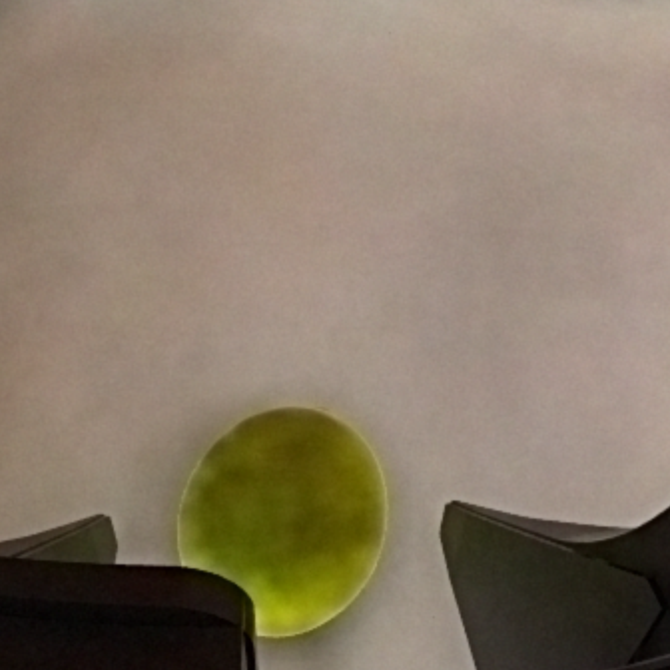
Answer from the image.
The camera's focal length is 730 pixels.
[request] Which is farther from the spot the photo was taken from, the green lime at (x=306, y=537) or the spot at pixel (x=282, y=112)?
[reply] The spot at pixel (x=282, y=112)
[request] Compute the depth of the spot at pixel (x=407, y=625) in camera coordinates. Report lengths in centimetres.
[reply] 20.1 centimetres
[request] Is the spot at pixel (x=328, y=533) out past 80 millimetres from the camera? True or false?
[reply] True
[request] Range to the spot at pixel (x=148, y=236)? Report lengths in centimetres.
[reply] 28.9 centimetres
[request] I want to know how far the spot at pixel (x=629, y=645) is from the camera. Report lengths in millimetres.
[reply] 79 millimetres
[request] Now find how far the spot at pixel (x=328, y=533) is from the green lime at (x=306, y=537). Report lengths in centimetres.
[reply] 0.5 centimetres
